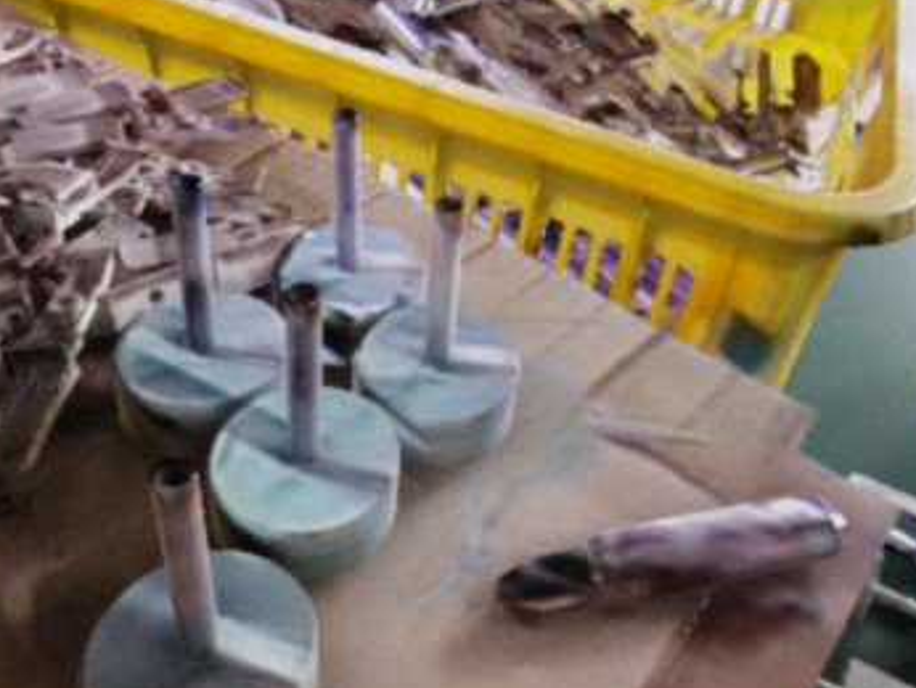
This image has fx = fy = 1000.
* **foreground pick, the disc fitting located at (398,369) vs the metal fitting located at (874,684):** the disc fitting
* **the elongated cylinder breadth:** 2.5 centimetres
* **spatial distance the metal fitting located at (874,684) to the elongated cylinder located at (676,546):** 42.6 centimetres
